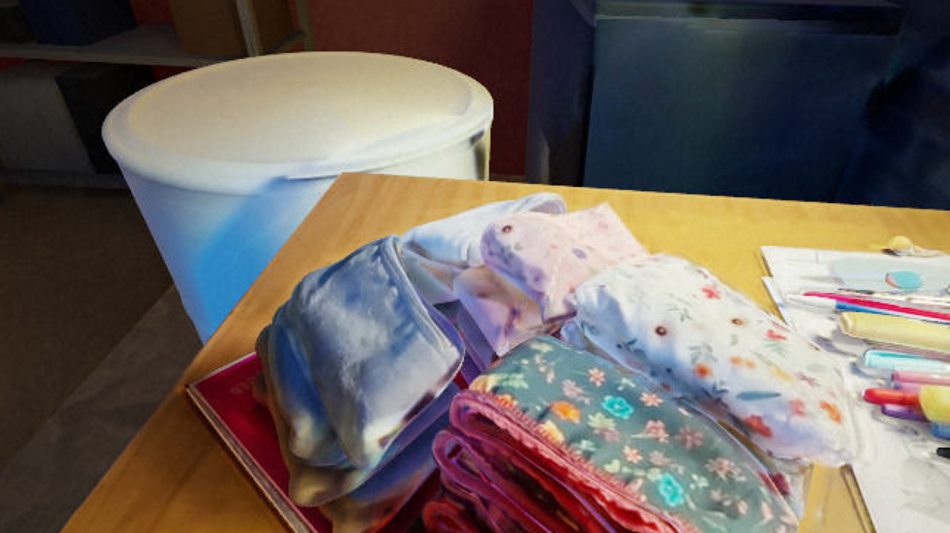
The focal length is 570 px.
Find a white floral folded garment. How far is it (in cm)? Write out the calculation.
Location: (743, 348)
Opposite edges: (600, 272), (857, 443)
Span in pixels = √((857 - 600)² + (443 - 272)²) = 309 px
Real span ≈ 13.4 cm
Distance = focal length × real span / span in pixels = 570 × 13.4 / 309 = 24.7 cm
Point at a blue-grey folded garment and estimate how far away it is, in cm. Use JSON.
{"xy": [292, 377], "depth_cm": 26.7}
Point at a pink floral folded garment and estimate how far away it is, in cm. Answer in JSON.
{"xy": [551, 255], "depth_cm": 29.1}
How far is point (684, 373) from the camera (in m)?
0.26
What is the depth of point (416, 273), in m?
0.35
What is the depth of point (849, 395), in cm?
36.7
